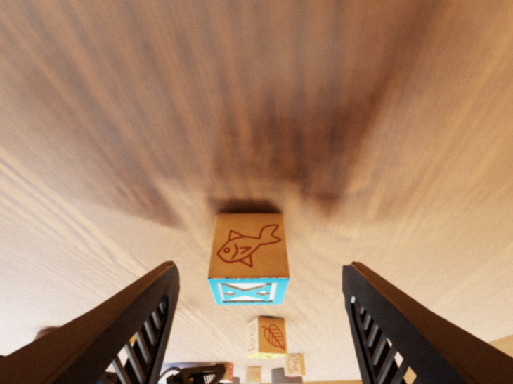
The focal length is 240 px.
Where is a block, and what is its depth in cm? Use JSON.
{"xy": [235, 260], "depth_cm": 8.8}
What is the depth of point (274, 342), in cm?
21.6
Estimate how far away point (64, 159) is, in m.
0.079
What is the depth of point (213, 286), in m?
0.088
